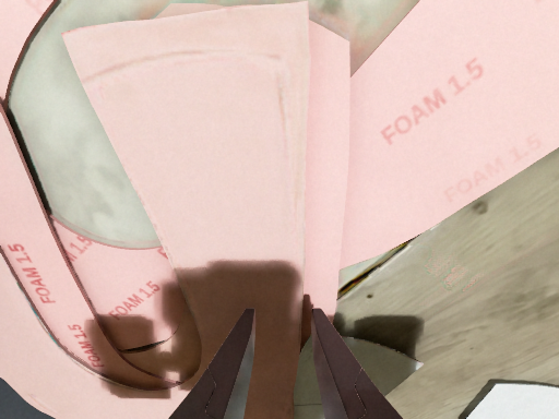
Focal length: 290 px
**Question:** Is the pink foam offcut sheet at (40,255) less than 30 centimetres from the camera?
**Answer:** Yes

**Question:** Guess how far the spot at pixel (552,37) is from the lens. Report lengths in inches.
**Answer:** 3.8

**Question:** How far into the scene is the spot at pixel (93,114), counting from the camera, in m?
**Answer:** 0.114

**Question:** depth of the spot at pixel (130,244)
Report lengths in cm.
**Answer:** 14.4

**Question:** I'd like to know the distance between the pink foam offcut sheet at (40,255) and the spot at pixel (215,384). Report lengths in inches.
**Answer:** 4.6

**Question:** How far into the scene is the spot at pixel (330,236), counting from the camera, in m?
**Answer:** 0.134

